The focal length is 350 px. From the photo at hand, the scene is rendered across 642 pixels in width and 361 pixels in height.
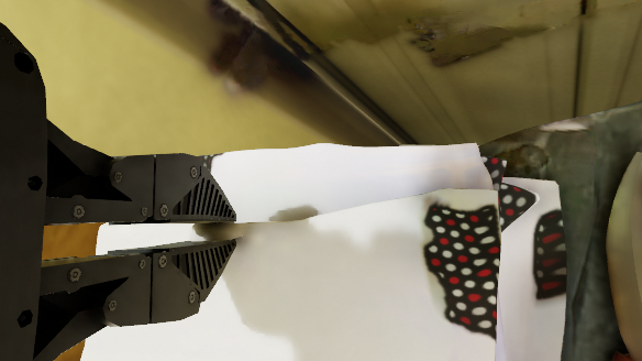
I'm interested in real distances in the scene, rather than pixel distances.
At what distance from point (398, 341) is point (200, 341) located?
12.0cm

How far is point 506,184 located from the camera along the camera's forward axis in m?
0.198

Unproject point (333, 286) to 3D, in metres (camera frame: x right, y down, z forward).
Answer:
(0.007, 0.055, 0.185)

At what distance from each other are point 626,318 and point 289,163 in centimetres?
20.5

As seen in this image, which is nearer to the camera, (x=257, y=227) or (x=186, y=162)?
(x=186, y=162)

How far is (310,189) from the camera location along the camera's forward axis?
0.233 m

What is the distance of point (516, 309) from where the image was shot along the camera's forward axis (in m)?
0.188

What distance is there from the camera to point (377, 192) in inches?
8.26

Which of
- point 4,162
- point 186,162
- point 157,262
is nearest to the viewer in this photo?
point 4,162

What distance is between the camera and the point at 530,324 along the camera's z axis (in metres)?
0.183

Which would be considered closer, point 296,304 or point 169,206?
point 169,206

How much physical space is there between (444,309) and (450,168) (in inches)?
3.04

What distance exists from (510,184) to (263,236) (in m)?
0.146

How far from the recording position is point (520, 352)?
0.598ft

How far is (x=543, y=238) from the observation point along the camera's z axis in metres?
0.189

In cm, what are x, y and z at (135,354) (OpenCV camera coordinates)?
(-11.5, 11.0, 23.7)

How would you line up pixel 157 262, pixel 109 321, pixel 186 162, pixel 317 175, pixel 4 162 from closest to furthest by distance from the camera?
pixel 4 162 → pixel 109 321 → pixel 157 262 → pixel 186 162 → pixel 317 175

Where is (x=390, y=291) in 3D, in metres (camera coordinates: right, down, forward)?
(0.035, 0.055, 0.173)

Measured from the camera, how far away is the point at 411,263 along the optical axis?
17.0cm

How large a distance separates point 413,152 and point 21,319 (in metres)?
0.184

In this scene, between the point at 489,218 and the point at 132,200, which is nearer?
the point at 132,200

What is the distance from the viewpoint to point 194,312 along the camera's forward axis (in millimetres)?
158
